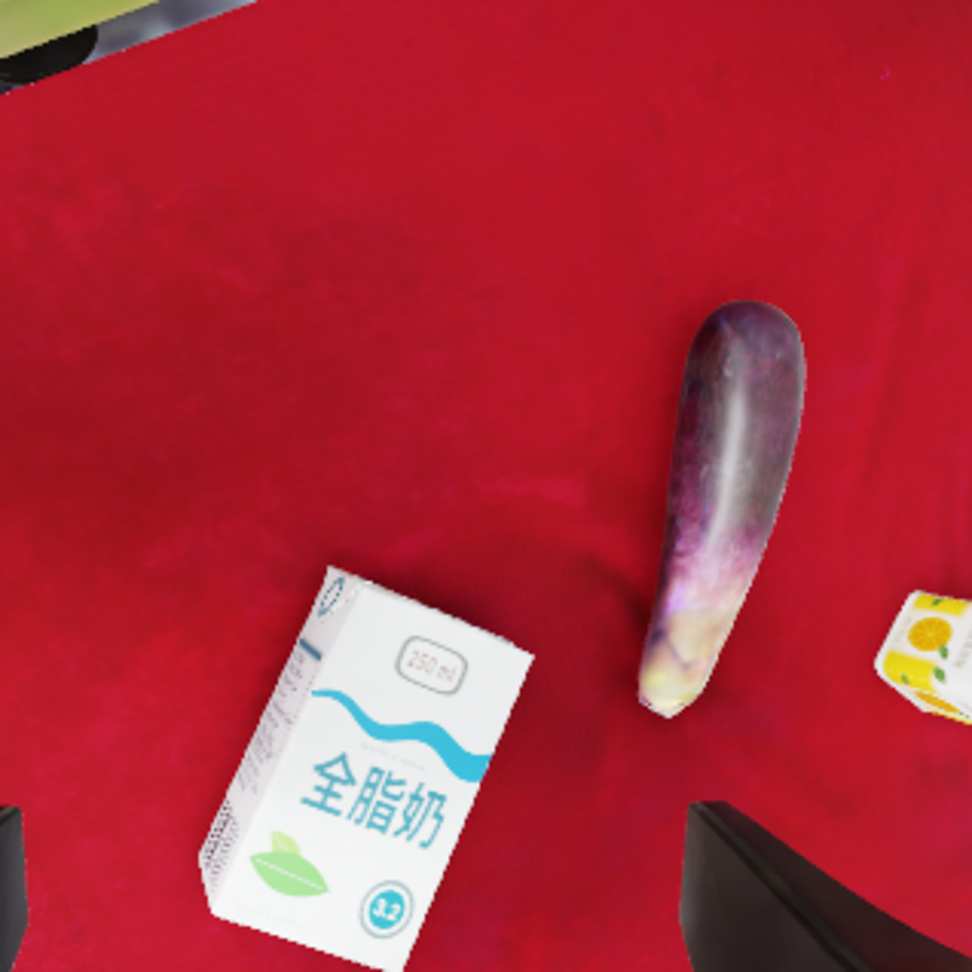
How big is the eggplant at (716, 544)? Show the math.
True size ≈ 14.8 cm
Edges: (691, 699), (757, 300)
Apparent size = √((757 − 691)² + (699 − 300)²) = 404 px
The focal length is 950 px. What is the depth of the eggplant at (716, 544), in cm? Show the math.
Depth = focal length × true size ÷ apparent size = 950 × 14.8 ÷ 404 = 34.8 cm
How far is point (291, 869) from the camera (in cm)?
28.3
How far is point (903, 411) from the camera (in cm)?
41.2
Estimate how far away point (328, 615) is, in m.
0.299
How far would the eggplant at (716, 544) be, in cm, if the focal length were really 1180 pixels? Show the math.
Depth = focal length × true size ÷ apparent size = 1180 × 14.8 ÷ 404 = 43.2 cm
